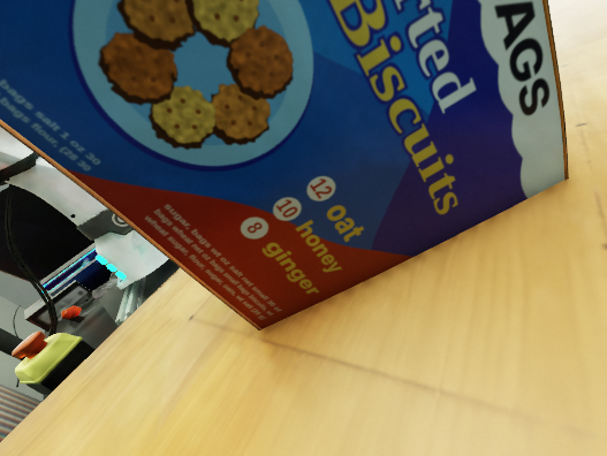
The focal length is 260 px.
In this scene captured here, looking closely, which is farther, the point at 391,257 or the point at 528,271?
the point at 391,257

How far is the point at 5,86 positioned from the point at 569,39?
0.545 meters

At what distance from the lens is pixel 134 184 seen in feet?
0.454

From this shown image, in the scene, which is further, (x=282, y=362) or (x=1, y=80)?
(x=282, y=362)

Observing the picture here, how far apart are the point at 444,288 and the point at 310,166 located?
10.4 cm

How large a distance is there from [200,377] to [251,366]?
47 mm

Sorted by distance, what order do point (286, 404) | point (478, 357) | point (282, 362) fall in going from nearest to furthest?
point (478, 357) → point (286, 404) → point (282, 362)

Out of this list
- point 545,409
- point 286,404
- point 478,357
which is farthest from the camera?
point 286,404

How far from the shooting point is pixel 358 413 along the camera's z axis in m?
0.120

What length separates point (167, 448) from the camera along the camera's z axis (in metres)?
0.166

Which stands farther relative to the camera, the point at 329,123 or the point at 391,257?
the point at 391,257

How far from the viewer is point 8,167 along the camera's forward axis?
449 millimetres

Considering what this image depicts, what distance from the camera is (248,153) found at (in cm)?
13.4

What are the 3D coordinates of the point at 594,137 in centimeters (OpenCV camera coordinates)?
(20.9, -6.4, 17.0)

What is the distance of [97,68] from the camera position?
0.383 ft

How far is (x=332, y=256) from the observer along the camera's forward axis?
169mm

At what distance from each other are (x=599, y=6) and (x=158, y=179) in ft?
2.066

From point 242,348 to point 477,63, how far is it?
22.8cm

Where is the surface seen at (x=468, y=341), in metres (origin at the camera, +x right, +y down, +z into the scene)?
(0.079, 0.054, 0.117)

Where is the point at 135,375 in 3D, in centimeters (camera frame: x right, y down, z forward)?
(-14.8, 13.3, 24.6)

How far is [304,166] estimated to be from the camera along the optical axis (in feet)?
0.453

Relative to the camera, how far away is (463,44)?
12.0 cm

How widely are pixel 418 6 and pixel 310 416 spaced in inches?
7.90
